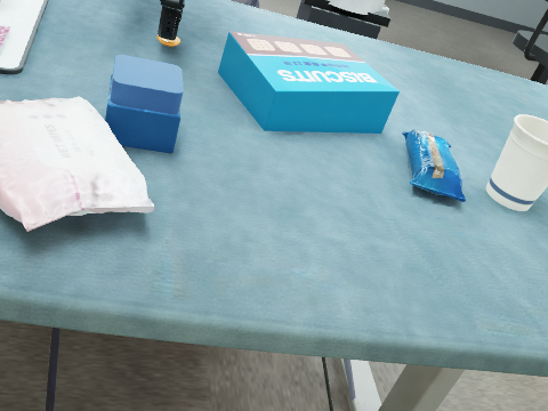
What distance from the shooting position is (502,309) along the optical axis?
473 millimetres

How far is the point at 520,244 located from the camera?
568 millimetres

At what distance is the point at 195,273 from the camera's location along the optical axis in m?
0.407

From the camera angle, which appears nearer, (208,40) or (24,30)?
(24,30)

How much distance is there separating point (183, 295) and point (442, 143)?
15.25 inches

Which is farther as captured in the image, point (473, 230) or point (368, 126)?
point (368, 126)

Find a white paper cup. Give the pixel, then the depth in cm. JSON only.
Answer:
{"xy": [538, 140], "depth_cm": 57.3}

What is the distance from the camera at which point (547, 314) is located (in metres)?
0.485

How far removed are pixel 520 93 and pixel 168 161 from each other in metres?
0.729

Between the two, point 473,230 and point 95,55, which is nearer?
point 473,230

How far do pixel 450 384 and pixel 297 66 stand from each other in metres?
0.655

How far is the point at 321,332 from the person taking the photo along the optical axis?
1.304 ft

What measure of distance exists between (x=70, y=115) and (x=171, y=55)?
26.9cm

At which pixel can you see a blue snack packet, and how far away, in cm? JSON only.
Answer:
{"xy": [425, 147], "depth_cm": 62.2}

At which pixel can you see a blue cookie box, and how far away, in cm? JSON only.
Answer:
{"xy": [321, 88], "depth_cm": 61.5}

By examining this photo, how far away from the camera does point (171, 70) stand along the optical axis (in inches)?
20.62

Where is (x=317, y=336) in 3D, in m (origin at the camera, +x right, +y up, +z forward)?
(0.030, -0.090, 0.397)

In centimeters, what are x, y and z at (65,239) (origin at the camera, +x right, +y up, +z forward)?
(-14.3, -2.3, 39.8)

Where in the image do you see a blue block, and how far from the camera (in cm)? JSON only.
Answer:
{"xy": [154, 101], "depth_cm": 49.0}

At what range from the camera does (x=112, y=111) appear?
1.600 ft

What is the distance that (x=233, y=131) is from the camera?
0.591 metres
